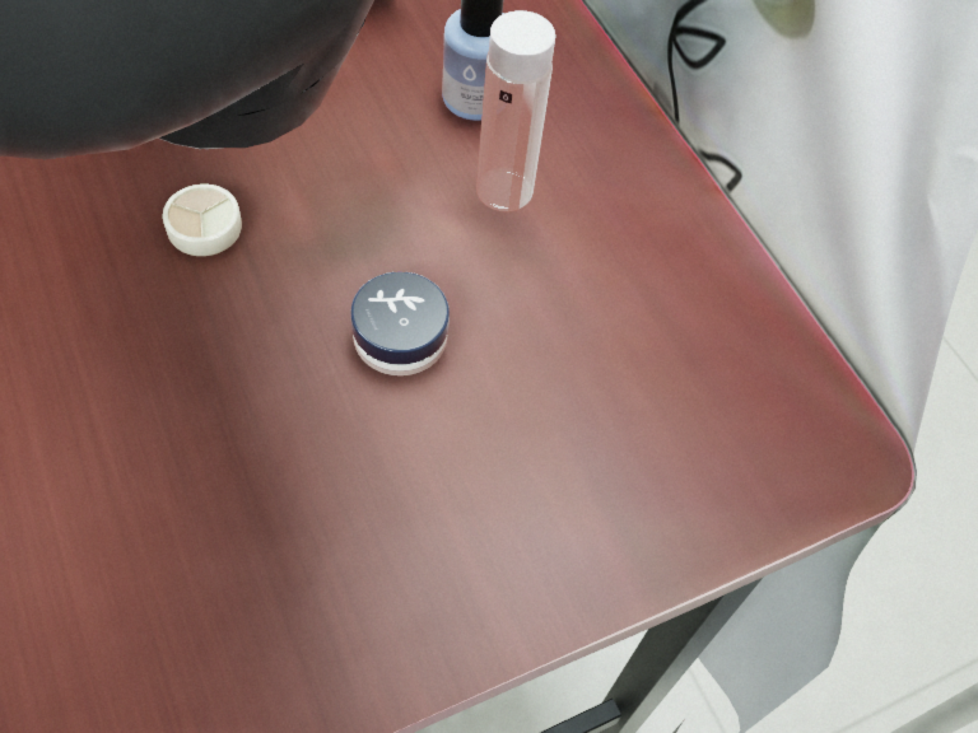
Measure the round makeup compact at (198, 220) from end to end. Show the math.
Real size ≈ 4.5 cm
Edges: (163, 220), (240, 220)
Size in the image = 240 - 163 = 77 px
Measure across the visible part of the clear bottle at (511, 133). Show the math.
Real size ≈ 3.5 cm
Edges: (481, 129), (541, 138)
Size in the image = √((541 - 481)² + (138 - 129)²) = 61 px
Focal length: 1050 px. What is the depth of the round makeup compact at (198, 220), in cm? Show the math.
Distance = focal length × real size / size in the image = 1050 × 4.5 / 77 = 61.4 cm
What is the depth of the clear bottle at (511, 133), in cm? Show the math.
Distance = focal length × real size / size in the image = 1050 × 3.5 / 61 = 60.2 cm
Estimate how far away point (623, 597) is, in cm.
53.8
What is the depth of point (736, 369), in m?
0.615
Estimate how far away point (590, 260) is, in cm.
65.0
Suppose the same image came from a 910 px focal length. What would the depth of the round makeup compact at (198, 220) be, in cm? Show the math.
Distance = focal length × real size / size in the image = 910 × 4.5 / 77 = 53.2 cm
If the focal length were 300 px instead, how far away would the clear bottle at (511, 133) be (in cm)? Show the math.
Distance = focal length × real size / size in the image = 300 × 3.5 / 61 = 17.2 cm
